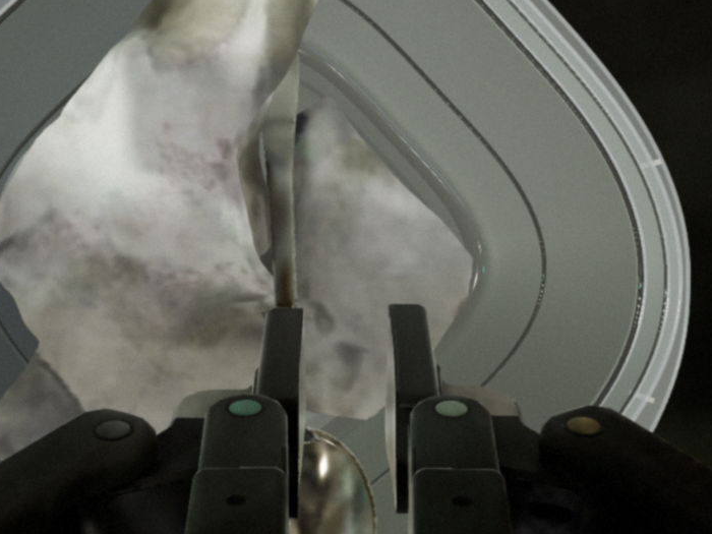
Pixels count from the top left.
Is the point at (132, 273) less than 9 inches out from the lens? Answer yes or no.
no
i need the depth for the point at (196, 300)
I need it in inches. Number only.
12.0
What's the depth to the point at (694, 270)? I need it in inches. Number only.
13.3
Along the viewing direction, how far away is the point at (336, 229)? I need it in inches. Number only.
12.4
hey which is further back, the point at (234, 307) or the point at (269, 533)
point at (234, 307)
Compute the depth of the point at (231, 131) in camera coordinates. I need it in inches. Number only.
10.8
